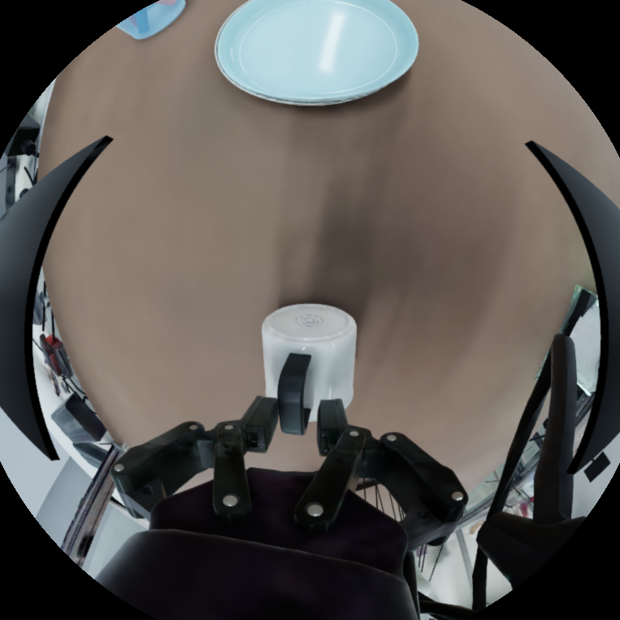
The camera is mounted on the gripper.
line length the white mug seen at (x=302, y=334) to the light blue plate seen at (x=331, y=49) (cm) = 26.9
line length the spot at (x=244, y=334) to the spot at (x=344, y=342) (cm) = 13.3
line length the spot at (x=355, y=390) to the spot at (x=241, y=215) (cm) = 25.2
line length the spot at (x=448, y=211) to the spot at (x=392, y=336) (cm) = 15.5
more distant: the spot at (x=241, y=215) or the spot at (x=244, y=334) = spot at (x=244, y=334)
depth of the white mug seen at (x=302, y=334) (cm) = 18.6
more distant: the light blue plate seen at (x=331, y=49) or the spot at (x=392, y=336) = spot at (x=392, y=336)
